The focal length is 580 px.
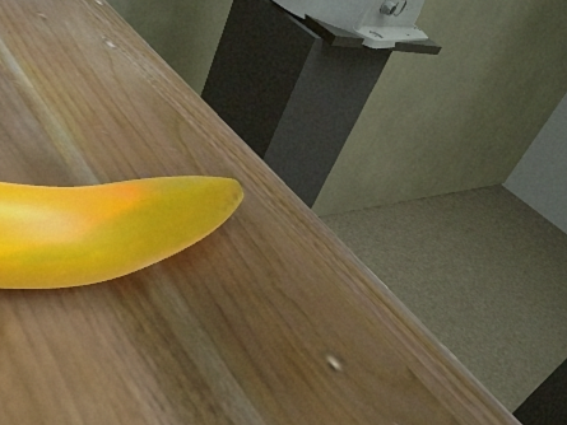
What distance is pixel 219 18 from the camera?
122.3cm

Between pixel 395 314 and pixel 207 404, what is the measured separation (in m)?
0.11

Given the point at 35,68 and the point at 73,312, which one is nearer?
the point at 73,312

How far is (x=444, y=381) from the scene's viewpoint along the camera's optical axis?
0.827 feet

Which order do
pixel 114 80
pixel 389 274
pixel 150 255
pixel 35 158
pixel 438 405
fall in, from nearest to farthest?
pixel 150 255 → pixel 438 405 → pixel 35 158 → pixel 114 80 → pixel 389 274

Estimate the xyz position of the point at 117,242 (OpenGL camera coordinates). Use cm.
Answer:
(-5.8, -1.0, -20.1)

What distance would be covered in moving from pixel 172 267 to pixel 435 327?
166.1 cm

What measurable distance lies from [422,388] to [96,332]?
0.13 m

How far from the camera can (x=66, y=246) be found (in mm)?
189

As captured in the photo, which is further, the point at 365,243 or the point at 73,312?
the point at 365,243

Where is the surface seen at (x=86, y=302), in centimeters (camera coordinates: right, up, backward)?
(-7.2, -3.3, -20.9)

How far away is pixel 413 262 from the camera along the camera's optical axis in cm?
204.1

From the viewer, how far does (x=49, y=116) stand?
295mm

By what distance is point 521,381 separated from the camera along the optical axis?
5.742 feet

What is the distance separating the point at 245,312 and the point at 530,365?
5.946 feet

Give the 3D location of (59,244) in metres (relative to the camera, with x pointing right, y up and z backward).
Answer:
(-0.074, -0.011, -0.188)

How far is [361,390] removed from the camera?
229 mm

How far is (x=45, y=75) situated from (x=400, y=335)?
239 millimetres

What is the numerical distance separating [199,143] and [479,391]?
0.628 ft

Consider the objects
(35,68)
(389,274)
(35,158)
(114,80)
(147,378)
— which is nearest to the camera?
(147,378)

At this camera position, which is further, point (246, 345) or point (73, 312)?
point (246, 345)

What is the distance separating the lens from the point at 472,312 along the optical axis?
193.6cm

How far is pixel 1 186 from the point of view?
0.19 m
